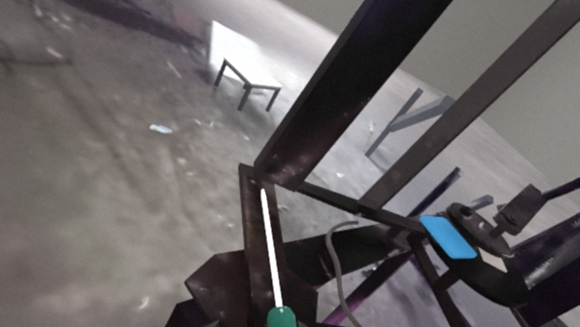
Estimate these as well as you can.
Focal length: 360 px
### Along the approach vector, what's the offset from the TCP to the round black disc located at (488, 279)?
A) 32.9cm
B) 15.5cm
B

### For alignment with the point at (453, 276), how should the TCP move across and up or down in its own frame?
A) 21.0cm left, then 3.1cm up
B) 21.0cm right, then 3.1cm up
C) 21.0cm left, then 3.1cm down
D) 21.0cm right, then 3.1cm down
D

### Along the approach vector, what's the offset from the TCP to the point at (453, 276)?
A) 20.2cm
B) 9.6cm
A

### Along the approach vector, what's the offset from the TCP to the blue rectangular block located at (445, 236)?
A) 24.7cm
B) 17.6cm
B

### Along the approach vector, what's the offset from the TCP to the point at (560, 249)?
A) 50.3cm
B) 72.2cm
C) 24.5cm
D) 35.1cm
C

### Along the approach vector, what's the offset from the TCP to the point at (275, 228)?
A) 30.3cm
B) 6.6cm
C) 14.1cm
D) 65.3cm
C

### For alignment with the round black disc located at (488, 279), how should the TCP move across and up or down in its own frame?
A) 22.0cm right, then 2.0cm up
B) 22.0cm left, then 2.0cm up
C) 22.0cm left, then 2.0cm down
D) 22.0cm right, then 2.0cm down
D

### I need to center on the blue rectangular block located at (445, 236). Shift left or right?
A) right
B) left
A

